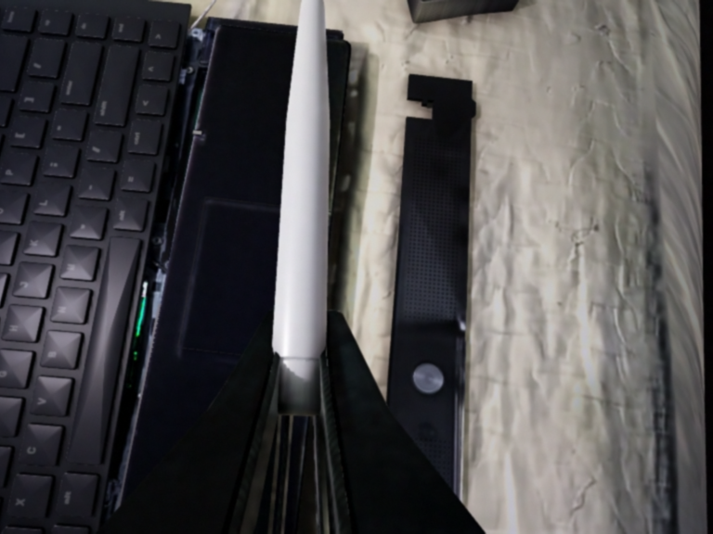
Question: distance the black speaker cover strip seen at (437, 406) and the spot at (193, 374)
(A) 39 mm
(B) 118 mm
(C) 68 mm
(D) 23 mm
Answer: B

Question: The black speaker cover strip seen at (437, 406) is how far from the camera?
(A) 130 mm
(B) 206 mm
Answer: B

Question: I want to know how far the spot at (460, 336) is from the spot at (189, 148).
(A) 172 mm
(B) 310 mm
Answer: A

